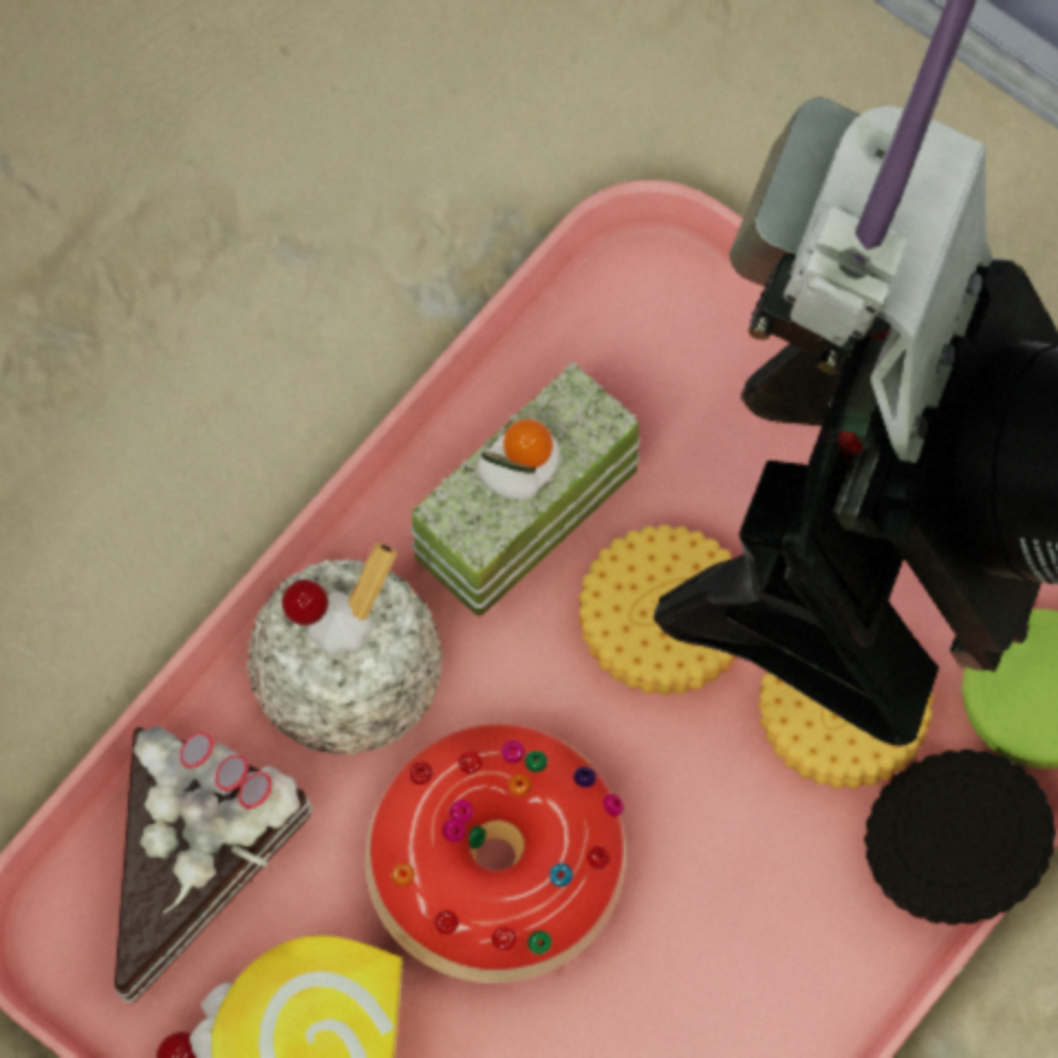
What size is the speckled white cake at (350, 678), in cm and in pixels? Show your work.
Actual size ≈ 5.3 cm
Edge pixels: (312, 564), (374, 748)
Size in pixels = sqrt((374 - 312)^2 + (748 - 564)^2) = 194 px
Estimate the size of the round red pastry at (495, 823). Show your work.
Actual size ≈ 7.0 cm
Edge pixels: (495, 722), (495, 982)
Size in pixels = 982 - 722 = 260 px
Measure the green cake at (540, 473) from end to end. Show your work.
Actual size ≈ 7.0 cm
Edge pixels: (434, 577), (617, 400)
Size in pixels = sqrt((617 - 434)^2 + (577 - 400)^2) = 255 px
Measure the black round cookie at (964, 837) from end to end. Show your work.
Actual size ≈ 5.2 cm
Edge pixels: (864, 837), (1055, 837)
Size in pixels = 1055 - 864 = 191 px
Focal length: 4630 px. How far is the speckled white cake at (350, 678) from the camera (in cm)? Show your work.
Distance from the camera = focal length * actual size / size in pixels = 4630 * 5.3 / 194 = 126.5 cm
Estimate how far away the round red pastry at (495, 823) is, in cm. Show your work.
Distance from the camera = focal length * actual size / size in pixels = 4630 * 7.0 / 260 = 124.7 cm
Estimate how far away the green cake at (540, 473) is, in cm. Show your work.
Distance from the camera = focal length * actual size / size in pixels = 4630 * 7.0 / 255 = 127.1 cm
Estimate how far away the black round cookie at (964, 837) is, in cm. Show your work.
Distance from the camera = focal length * actual size / size in pixels = 4630 * 5.2 / 191 = 126.1 cm
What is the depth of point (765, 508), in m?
1.081
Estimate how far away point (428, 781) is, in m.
1.228
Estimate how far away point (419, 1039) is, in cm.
122.7
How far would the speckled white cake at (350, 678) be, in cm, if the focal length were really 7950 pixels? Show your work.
Distance from the camera = focal length * actual size / size in pixels = 7950 * 5.3 / 194 = 217.2 cm
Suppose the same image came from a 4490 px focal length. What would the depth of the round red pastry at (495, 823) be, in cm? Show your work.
Distance from the camera = focal length * actual size / size in pixels = 4490 * 7.0 / 260 = 120.9 cm
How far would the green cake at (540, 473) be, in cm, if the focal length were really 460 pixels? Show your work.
Distance from the camera = focal length * actual size / size in pixels = 460 * 7.0 / 255 = 12.6 cm
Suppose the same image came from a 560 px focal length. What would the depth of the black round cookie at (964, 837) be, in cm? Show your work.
Distance from the camera = focal length * actual size / size in pixels = 560 * 5.2 / 191 = 15.2 cm
